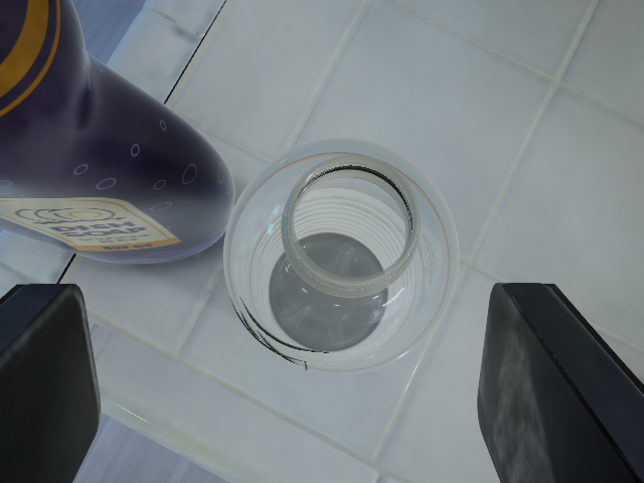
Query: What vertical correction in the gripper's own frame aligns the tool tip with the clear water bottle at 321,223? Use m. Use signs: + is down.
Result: 0.046
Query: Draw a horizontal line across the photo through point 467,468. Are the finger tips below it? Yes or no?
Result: no
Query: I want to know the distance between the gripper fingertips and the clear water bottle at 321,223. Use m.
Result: 0.190
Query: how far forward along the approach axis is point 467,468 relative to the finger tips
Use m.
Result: 0.160
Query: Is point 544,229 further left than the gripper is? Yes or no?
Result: no
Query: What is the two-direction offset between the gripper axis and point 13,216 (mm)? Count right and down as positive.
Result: -99, 21
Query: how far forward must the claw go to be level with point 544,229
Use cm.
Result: 22.0
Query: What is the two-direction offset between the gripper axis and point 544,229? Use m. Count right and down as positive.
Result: 0.120, 0.062
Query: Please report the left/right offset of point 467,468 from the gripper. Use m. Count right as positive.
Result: 0.075
